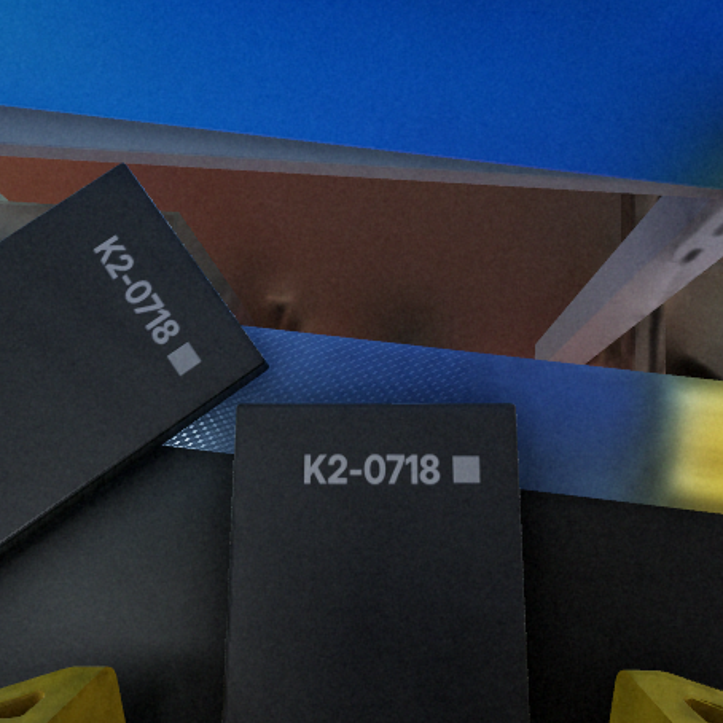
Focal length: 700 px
Range to the spot at pixel <211, 406> (inches)?
=> The estimated depth of the spot at pixel <211, 406> from the camera is 4.5 inches.
The spot at pixel <203, 40> farther than the spot at pixel <82, 449> by (inches)?
=> Subtracting the depth of the spot at pixel <82, 449> from that of the spot at pixel <203, 40> gives 6.6 inches.
If I drew a straight line from the spot at pixel <381, 105> to the spot at pixel <241, 677>, how long would it be (inches)?
=> Measured point to point, the spot at pixel <381, 105> and the spot at pixel <241, 677> are 10.1 inches apart.
Tell me the distance from the camera to the spot at pixel <381, 105>. Use inches.
=> The spot at pixel <381, 105> sits 11.9 inches from the camera.
In this picture, how far from the camera is the spot at pixel <241, 677> (inches)?
=> From the viewpoint of this photo, the spot at pixel <241, 677> is 4.0 inches away.
The spot at pixel <160, 297> is it farther from camera than the spot at pixel <413, 2>? (Y/N)
=> N
Distance of the spot at pixel <211, 406> relative to the spot at pixel <160, 297> (inches)?
=> distance from the spot at pixel <160, 297> to the spot at pixel <211, 406> is roughly 0.8 inches
Measure the straight-line distance from the spot at pixel <413, 2> to the spot at pixel <203, 40>. Use inches.
=> The actual distance between the spot at pixel <413, 2> and the spot at pixel <203, 40> is close to 3.5 inches.
